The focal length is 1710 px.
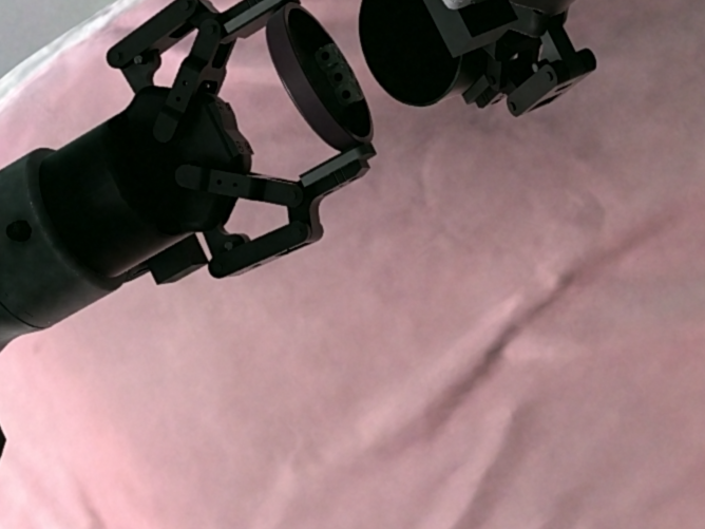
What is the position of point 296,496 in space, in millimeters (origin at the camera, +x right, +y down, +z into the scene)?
(-36, 148, 1092)

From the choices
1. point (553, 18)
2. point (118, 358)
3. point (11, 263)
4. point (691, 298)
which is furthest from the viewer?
point (118, 358)

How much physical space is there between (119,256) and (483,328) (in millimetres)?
266

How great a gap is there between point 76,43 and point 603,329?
1.287ft

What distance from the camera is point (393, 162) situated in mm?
1079

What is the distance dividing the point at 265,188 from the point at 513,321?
24.3cm

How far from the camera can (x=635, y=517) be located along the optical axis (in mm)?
1045

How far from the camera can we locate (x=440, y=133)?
1073mm

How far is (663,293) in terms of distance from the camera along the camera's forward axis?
1.042m

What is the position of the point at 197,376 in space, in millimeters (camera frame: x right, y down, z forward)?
(-100, 73, 1108)

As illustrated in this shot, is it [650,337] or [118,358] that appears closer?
[650,337]

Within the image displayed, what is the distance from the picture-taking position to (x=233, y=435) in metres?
1.103

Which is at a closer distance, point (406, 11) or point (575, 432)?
point (406, 11)

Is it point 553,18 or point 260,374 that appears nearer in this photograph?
point 553,18

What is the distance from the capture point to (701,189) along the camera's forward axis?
1.036 metres

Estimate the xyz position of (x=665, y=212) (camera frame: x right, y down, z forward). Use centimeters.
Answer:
(19.0, -3.1, 104.0)

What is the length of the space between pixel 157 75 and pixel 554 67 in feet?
1.189

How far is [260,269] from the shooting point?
43.26 inches

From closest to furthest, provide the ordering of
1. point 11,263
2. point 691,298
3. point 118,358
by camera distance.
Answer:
point 11,263 < point 691,298 < point 118,358

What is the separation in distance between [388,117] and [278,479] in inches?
9.53

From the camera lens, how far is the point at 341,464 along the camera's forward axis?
3.561 feet

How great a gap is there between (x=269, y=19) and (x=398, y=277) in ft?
0.850

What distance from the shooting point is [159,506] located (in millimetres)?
1113
